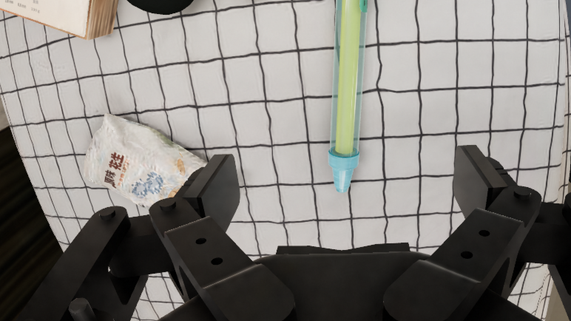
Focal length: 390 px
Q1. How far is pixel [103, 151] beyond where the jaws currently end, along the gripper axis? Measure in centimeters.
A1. 21 centimeters.

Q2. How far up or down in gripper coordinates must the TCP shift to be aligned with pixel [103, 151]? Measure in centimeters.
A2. Down 9 centimeters.

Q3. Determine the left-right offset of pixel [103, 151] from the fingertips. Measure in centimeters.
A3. Left 27 centimeters.

